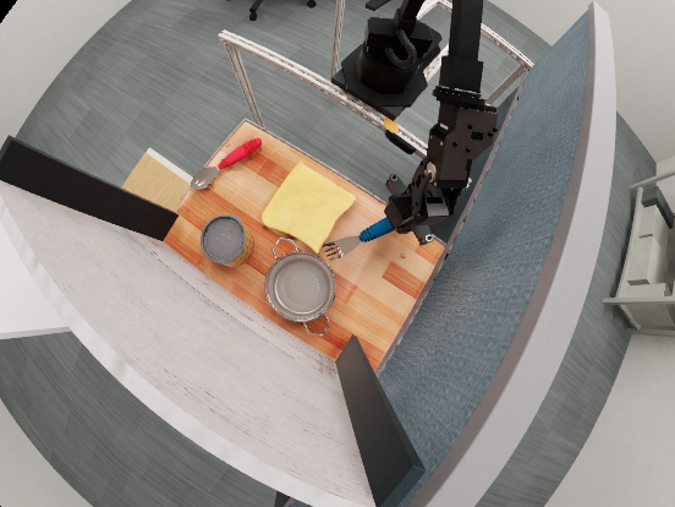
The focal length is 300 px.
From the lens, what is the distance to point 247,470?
4.03 inches

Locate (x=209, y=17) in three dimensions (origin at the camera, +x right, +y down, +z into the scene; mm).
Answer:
(-847, -1509, 1371)

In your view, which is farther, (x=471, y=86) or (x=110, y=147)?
(x=110, y=147)

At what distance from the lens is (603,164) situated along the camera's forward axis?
191mm

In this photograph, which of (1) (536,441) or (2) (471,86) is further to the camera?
(1) (536,441)

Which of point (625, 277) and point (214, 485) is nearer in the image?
point (214, 485)

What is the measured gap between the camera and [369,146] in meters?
1.296

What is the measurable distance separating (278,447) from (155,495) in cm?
173.3

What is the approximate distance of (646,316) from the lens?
1.061 m

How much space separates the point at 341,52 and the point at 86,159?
1.545 meters

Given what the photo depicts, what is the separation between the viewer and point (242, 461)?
0.338ft

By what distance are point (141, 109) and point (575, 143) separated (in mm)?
1815

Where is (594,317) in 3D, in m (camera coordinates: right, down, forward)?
(1.526, 0.371, 1.266)

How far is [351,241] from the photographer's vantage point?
1.390 feet

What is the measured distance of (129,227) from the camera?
336mm

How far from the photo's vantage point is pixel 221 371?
0.169 meters

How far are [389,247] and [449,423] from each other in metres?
0.307
